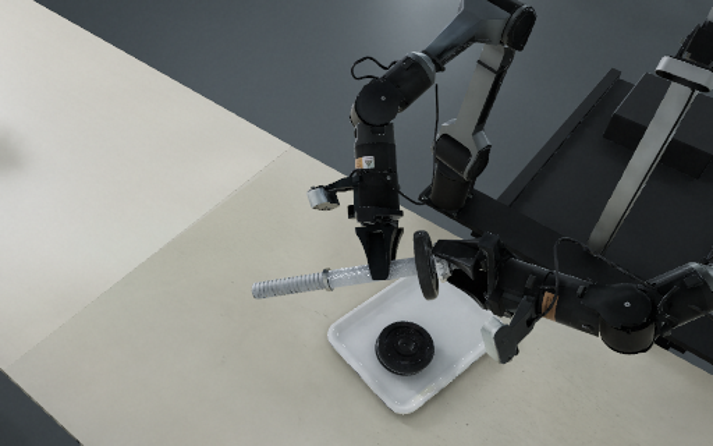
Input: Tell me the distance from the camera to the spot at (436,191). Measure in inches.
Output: Close to 45.4 in.
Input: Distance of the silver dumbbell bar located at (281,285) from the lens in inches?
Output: That's 32.7 in.
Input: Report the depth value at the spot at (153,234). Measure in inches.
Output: About 44.5 in from the camera.
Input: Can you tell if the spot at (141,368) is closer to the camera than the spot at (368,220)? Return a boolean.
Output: False
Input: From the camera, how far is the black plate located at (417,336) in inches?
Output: Looks like 38.6 in.
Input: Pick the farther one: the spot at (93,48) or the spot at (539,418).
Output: Looks like the spot at (93,48).
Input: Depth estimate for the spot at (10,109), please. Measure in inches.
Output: The camera is 53.4 in from the spot at (10,109).
